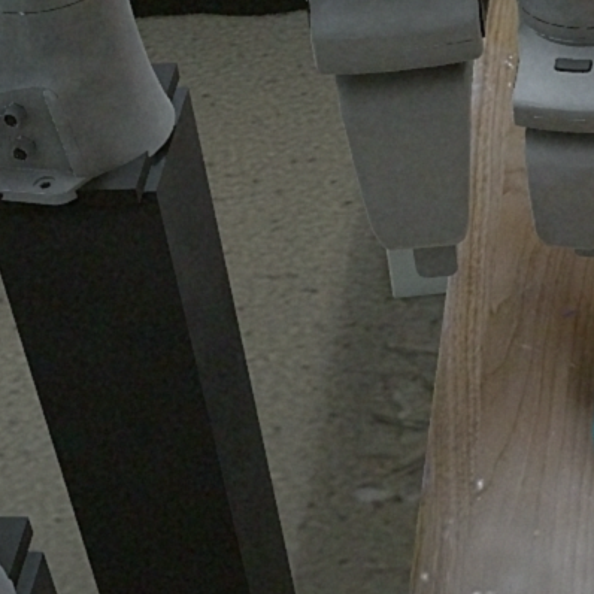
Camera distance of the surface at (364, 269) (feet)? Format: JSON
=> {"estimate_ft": 8.8}
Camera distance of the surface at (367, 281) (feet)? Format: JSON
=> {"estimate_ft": 8.7}
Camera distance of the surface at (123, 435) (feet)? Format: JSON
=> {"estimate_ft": 5.2}
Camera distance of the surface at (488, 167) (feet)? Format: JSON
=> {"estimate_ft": 4.5}
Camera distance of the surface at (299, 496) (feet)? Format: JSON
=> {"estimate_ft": 7.7}
